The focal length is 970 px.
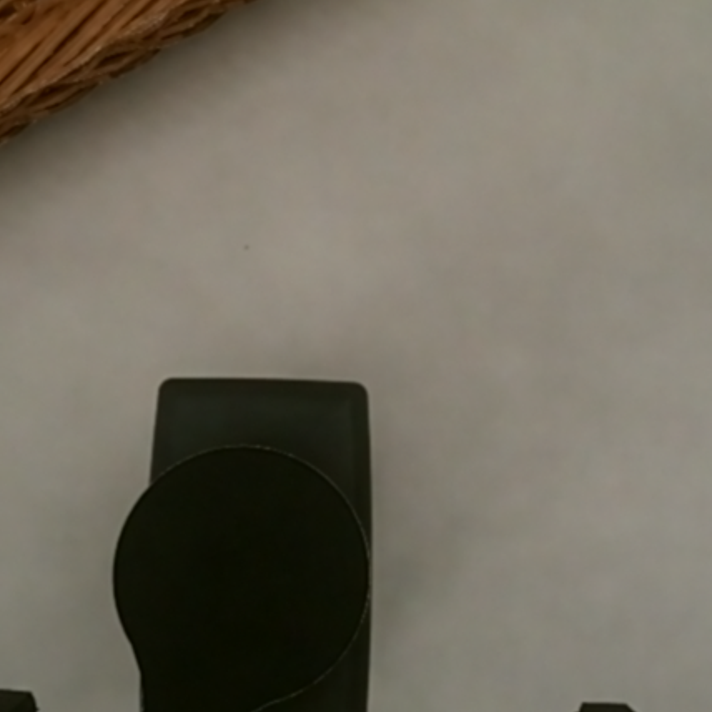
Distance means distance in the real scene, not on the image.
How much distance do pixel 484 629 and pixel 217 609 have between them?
0.488 feet

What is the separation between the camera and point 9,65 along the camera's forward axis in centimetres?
19.1

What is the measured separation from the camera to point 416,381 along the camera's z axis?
26.0 cm

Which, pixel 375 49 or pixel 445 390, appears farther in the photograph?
pixel 375 49

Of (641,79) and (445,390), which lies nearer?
(445,390)

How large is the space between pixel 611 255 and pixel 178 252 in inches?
4.61

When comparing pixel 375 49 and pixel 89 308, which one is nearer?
pixel 89 308

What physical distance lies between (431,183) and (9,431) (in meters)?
0.132

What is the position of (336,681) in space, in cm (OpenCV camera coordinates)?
(-0.3, 4.9, 14.2)

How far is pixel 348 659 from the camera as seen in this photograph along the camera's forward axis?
0.143m

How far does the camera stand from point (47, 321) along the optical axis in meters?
0.259

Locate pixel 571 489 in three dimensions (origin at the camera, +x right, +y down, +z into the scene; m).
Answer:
(0.056, 0.035, 0.255)

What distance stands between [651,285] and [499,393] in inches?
2.02

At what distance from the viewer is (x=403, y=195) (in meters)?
0.272

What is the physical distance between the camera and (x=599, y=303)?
267mm

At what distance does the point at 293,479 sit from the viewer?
0.115 meters

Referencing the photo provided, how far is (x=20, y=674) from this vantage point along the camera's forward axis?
237 millimetres
